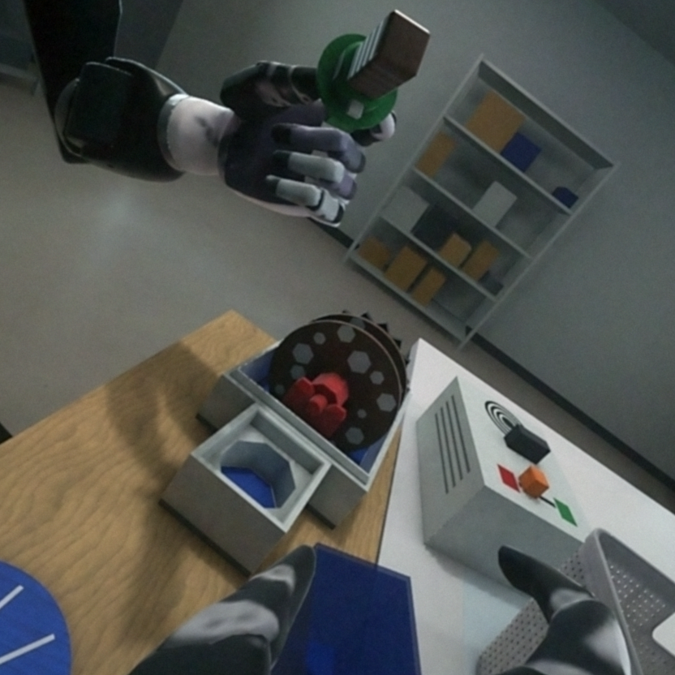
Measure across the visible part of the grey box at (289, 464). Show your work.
Actual size: about 13.0 cm
Opposite edges: (204, 425), (361, 498)
Size in the image = sqrt((361 - 204)^2 + (498 - 425)^2) = 173 px
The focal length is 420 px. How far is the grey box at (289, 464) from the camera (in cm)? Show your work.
Depth = focal length * actual size / size in the image = 420 * 13.0 / 173 = 31.6 cm
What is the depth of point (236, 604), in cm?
10.5
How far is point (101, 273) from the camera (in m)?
1.57
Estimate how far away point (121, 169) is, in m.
0.32
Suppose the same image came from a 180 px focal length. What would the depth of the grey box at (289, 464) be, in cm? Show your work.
Depth = focal length * actual size / size in the image = 180 * 13.0 / 173 = 13.5 cm
